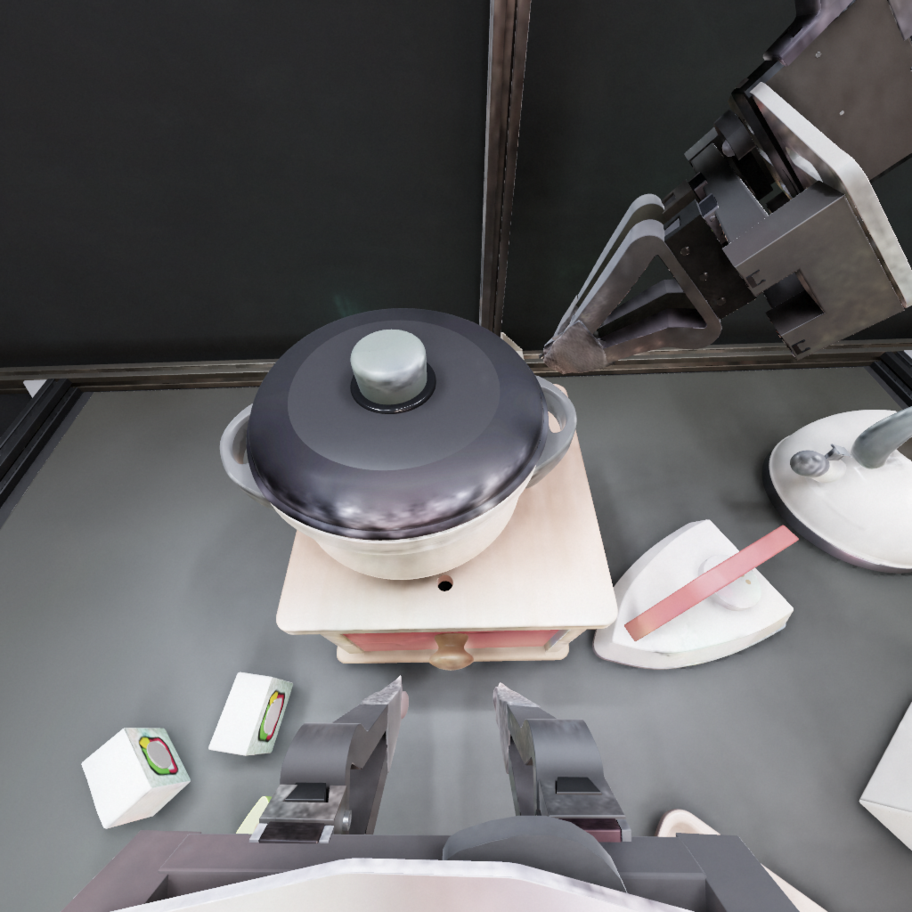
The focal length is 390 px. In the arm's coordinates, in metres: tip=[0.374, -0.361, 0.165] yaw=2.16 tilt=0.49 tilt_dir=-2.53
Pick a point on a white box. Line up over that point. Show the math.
White box: pixel (143, 776)
Going straight down, the gripper lands at: (453, 707)
Offset right in the image ≈ -0.158 m
Offset up in the image ≈ -0.031 m
Image right, in the arm's axes = (cos(yaw), sin(yaw)) = (cos(2.16), sin(2.16)) = (-0.556, 0.831)
Image up, in the arm's axes = (-sin(yaw), cos(yaw)) = (-0.831, -0.556)
Move = offset right × image right + offset up × image up = -0.158 × (-0.556, 0.831) + (-0.031) × (-0.831, -0.556) = (0.114, -0.114) m
Goal = tip + move = (0.374, -0.361) + (0.114, -0.114) = (0.488, -0.475) m
Distance to move = √(0.114² + (-0.114)²) = 0.161 m
Lined up already (within 0.02 m)? 0.161 ≥ 0.02, so no
